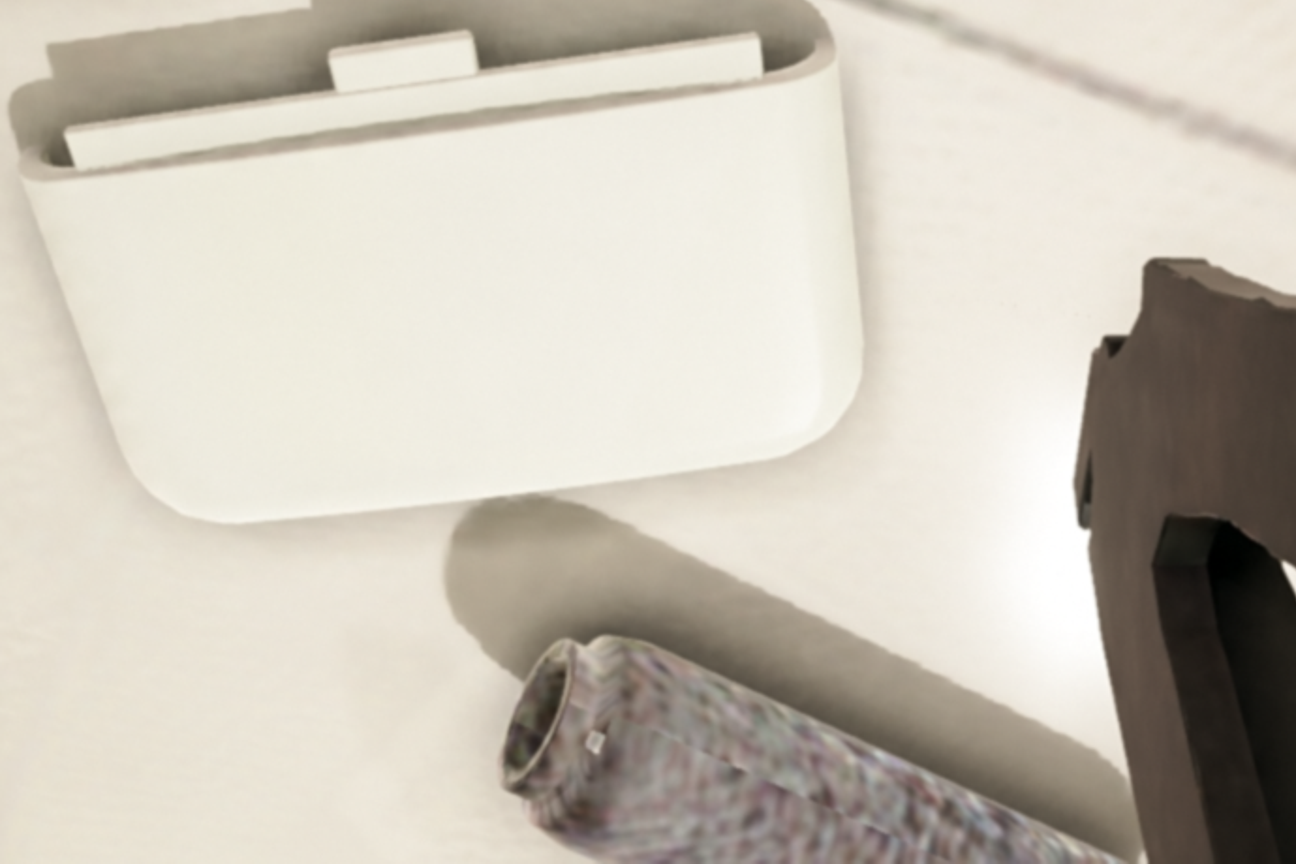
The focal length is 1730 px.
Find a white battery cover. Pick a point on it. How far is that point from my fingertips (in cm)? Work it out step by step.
Where the fingertips would meet: pixel (409, 410), depth ≈ 8.6 cm
White battery cover: pixel (310, 237), depth ≈ 11.1 cm
Forward = object depth − fingertip depth = 11.1 − 8.6 = 2.5 cm
Right of the fingertips ≈ -1.0 cm
Down from the fingertips ≈ -1.0 cm
Straight-line distance = √(forward² + right² + down²) = √(2.5² + (-1.0)² + (-1.0)²) = 2.9 cm
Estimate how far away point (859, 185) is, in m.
0.116
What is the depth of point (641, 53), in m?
0.106
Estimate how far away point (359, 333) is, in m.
0.115
